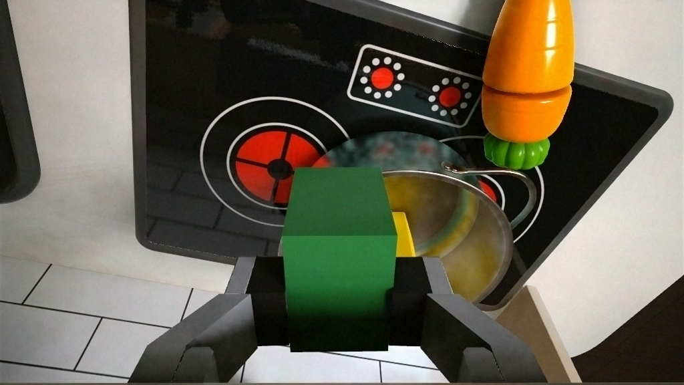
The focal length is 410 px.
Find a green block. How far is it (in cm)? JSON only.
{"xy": [351, 291], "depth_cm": 9.9}
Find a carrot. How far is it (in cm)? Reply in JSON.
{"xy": [529, 25], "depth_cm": 16.1}
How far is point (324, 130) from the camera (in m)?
0.222
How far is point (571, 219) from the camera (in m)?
0.264
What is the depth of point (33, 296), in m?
0.270
